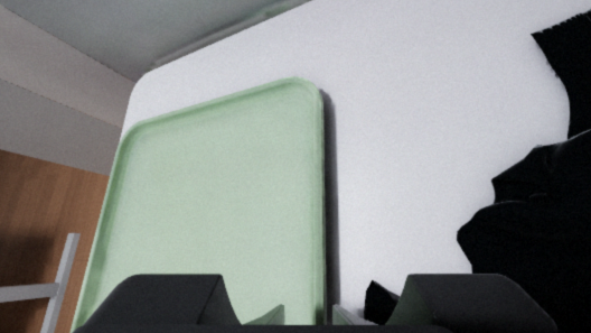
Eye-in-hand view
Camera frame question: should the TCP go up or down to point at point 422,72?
up
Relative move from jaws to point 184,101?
left by 14.4 centimeters; up by 9.2 centimeters; forward by 20.2 centimeters
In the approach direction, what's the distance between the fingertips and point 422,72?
approx. 9.4 centimeters
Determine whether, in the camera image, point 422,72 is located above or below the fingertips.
above
